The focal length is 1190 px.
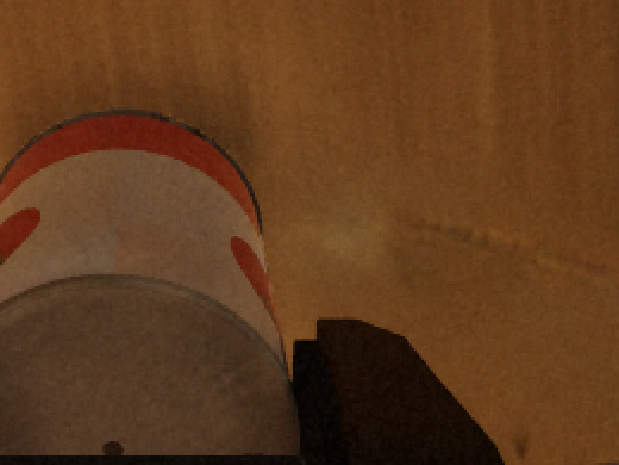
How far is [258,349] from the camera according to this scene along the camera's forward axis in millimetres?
139

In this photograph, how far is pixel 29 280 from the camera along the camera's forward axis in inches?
5.44

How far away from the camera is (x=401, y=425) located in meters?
0.13

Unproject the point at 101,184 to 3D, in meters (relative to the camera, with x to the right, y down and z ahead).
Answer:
(-0.028, -0.006, 0.159)

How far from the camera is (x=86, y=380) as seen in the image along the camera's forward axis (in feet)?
0.45

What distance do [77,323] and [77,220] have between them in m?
0.02

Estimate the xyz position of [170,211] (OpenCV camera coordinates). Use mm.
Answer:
(-18, -3, 155)

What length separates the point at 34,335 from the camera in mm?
135

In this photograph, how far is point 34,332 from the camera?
135 mm

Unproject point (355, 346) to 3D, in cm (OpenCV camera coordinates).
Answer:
(0.5, 1.4, 14.8)

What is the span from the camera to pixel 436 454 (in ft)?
0.41

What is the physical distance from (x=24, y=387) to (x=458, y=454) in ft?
0.16

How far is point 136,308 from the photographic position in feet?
0.44

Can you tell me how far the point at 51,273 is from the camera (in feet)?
0.45

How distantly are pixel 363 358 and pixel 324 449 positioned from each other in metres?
0.02
